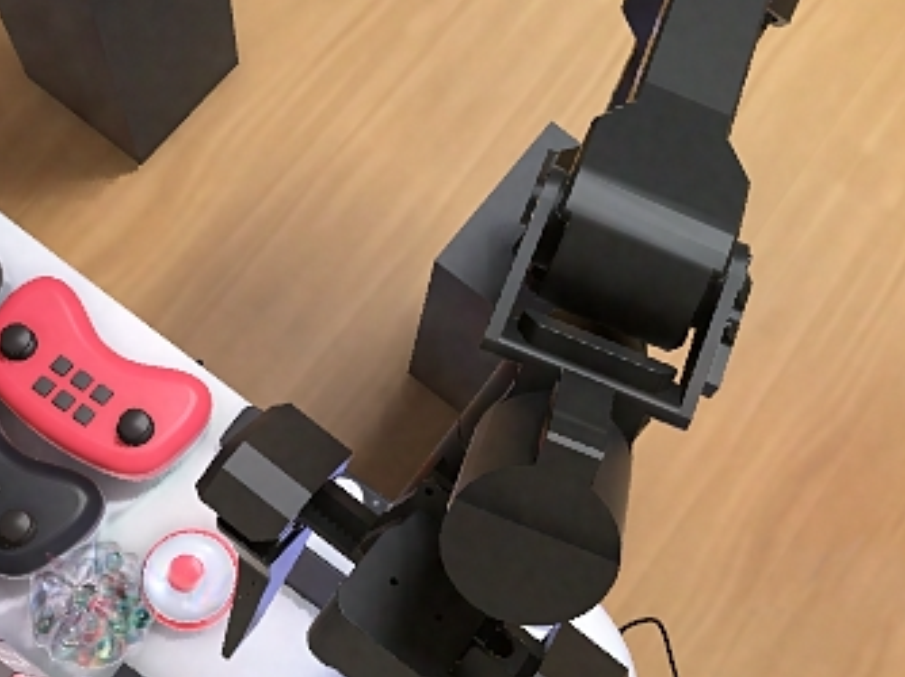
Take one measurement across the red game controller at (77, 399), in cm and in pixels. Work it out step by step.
Actual size: about 7.0 cm
Endpoints: (48, 441), (113, 351)
Size in the image = sqrt((113 - 48)^2 + (441 - 351)^2) = 111 px
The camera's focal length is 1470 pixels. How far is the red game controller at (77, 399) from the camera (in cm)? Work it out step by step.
Depth = focal length * actual size / size in the image = 1470 * 7.0 / 111 = 92.7 cm
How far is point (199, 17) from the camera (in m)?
1.277
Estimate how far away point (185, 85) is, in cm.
135.4
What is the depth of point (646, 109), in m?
0.537
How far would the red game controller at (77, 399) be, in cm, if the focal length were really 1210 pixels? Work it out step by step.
Depth = focal length * actual size / size in the image = 1210 * 7.0 / 111 = 76.3 cm
